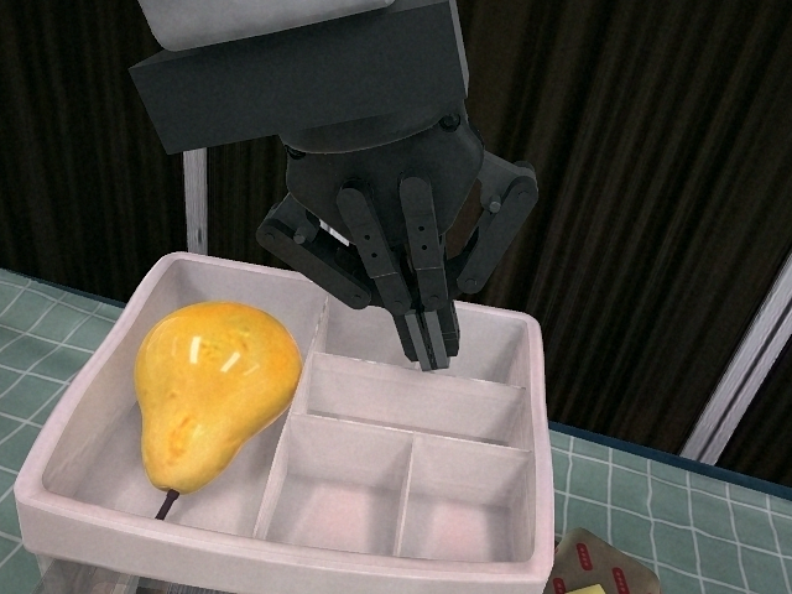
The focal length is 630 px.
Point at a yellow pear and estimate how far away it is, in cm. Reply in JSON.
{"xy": [250, 378], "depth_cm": 28.6}
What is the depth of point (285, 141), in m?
0.24
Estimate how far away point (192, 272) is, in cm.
35.8
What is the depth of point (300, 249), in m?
0.28
